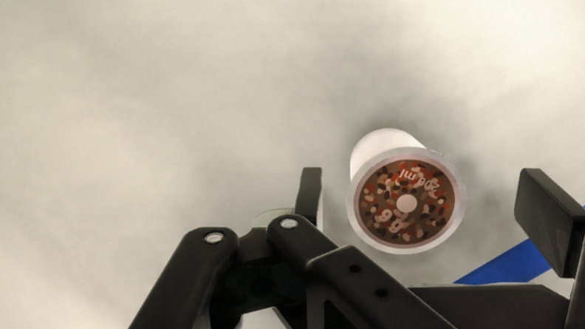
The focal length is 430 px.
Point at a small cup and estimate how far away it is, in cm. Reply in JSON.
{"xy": [405, 208], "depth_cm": 16.6}
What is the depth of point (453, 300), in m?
0.093
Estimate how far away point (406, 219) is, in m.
0.168
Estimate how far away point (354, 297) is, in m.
0.084
